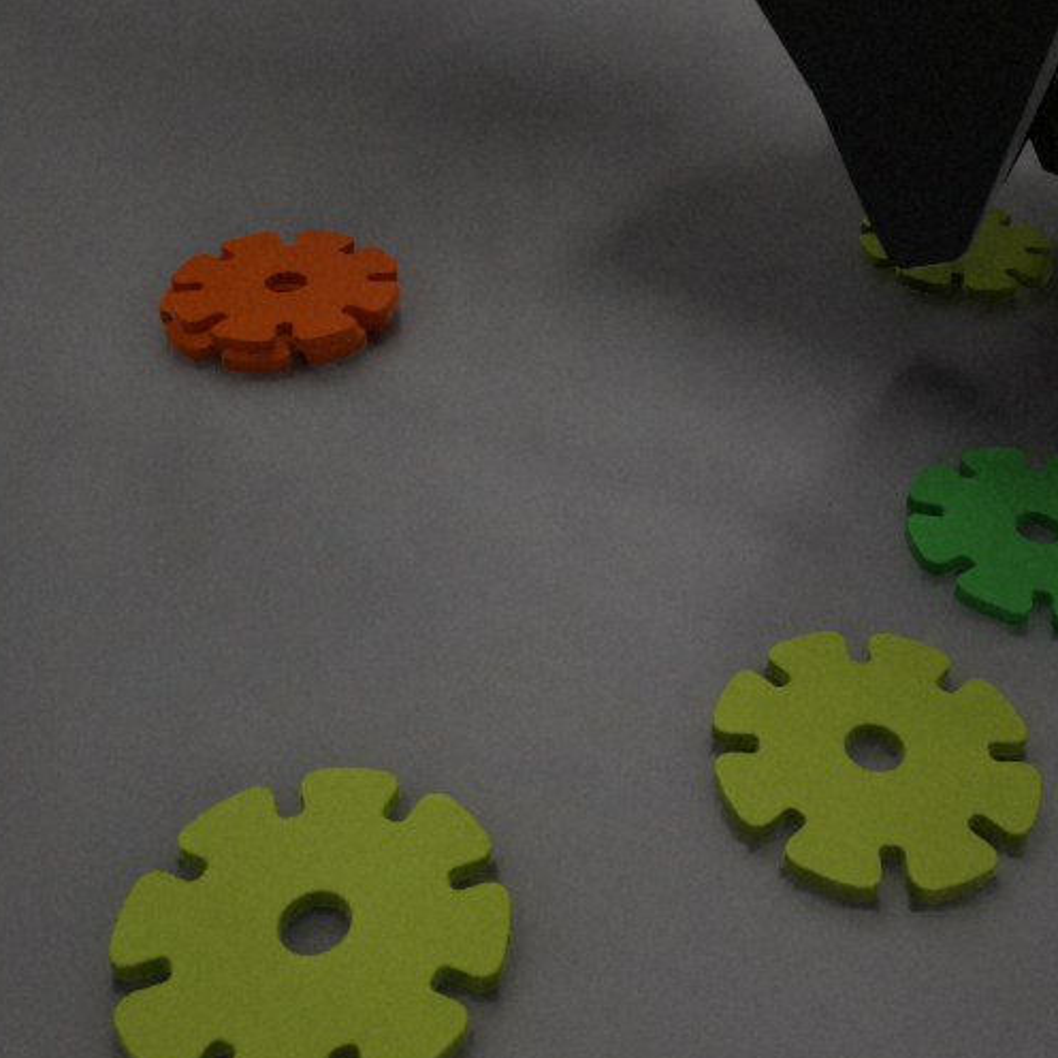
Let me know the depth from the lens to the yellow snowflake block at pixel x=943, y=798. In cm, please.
12.5 cm
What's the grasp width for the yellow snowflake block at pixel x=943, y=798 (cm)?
3.1 cm
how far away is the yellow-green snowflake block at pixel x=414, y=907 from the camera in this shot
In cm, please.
11.2 cm
